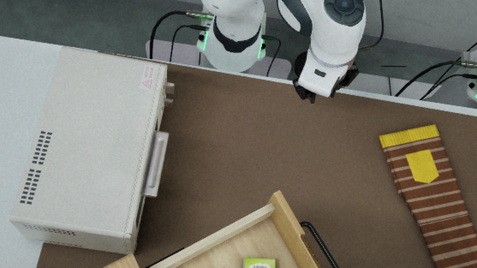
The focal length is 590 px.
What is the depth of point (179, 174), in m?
1.337
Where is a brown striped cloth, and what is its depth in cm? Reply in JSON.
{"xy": [438, 202], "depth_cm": 140.8}
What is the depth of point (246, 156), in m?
1.383
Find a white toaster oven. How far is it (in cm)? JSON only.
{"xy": [62, 187], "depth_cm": 109.1}
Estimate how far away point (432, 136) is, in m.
1.479
